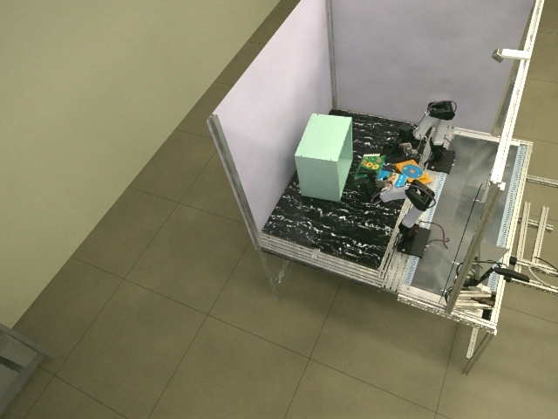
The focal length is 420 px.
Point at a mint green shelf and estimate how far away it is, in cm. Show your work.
Position in the image: (318, 141)
Edges: (319, 198), (328, 115)
Size in pixels = sqrt((328 - 319)^2 + (198 - 115)^2) = 83 px
Real size: about 48.5 cm
Depth = focal length * real size / size in pixels = 420 * 48.5 / 83 = 245.4 cm
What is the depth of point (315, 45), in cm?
246.3
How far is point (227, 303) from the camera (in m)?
3.057
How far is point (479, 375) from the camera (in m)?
2.515
